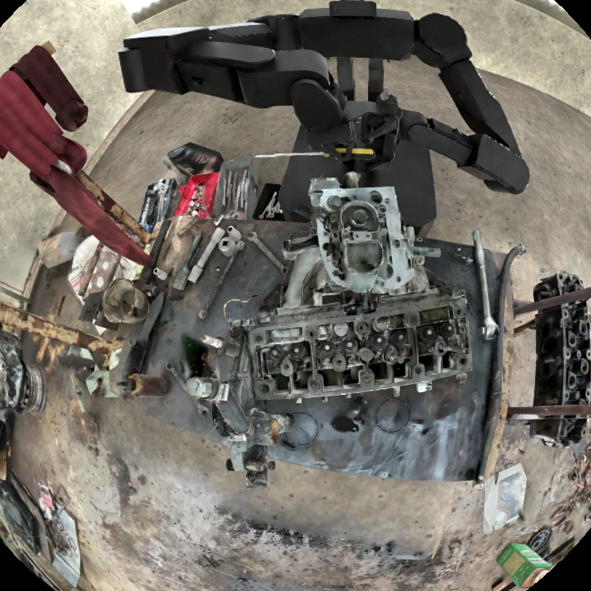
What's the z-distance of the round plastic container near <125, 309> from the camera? Estimated at 57.3 centimeters.
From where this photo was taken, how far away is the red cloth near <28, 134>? The camera is 24.2 centimeters from the red cloth near <28, 134>.
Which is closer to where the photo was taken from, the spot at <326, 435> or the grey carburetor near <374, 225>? The grey carburetor near <374, 225> is closer.
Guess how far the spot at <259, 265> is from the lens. I'd estimate 59.4 centimeters.
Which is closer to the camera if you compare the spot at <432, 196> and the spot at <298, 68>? That's the spot at <298, 68>.
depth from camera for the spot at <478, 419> 41.1 centimeters from the camera.
